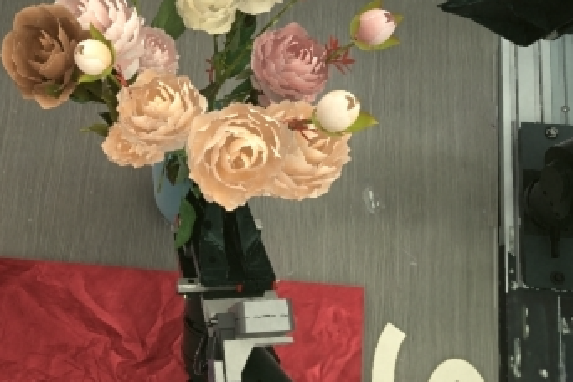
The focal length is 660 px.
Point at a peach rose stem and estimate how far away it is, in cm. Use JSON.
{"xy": [232, 151], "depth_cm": 37.3}
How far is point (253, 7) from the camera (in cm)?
47.1
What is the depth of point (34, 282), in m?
0.781
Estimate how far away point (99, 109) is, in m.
0.836
